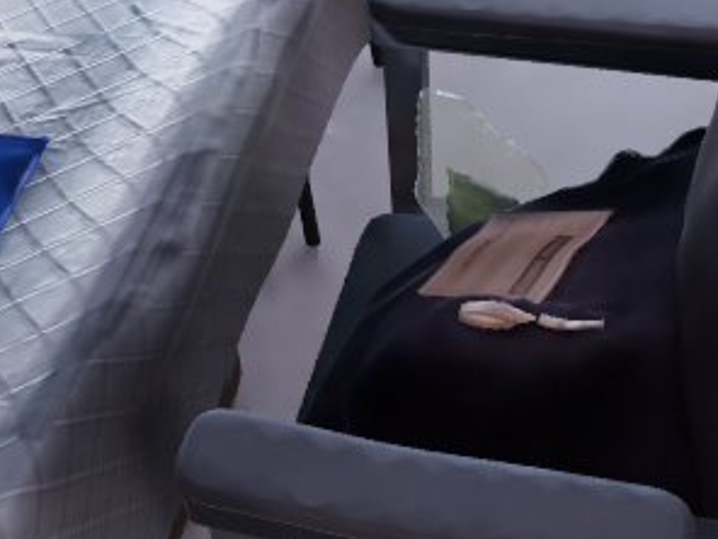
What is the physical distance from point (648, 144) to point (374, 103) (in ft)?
1.369

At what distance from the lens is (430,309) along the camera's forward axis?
3.352 ft

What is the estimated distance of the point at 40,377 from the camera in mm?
858

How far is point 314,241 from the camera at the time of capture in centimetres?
194.3

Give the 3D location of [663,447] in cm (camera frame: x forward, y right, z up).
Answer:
(94.8, 20.2, -11.9)

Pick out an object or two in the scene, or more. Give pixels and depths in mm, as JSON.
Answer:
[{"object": "flat brown rectangle", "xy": [503, 244], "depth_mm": 1085}]

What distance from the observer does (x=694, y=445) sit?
93.8 cm

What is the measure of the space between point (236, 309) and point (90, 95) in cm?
21.8

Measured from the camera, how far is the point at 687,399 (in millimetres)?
942

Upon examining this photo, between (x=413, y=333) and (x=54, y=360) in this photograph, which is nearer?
(x=54, y=360)

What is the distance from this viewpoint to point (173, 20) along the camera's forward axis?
44.06 inches

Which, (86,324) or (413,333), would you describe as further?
(413,333)

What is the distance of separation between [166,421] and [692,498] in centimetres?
36.8

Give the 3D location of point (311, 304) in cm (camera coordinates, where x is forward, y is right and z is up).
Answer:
(187.1, -6.5, -4.8)

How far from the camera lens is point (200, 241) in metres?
0.980

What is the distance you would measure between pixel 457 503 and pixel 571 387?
0.507ft

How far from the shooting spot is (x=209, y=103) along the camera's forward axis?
3.423 ft
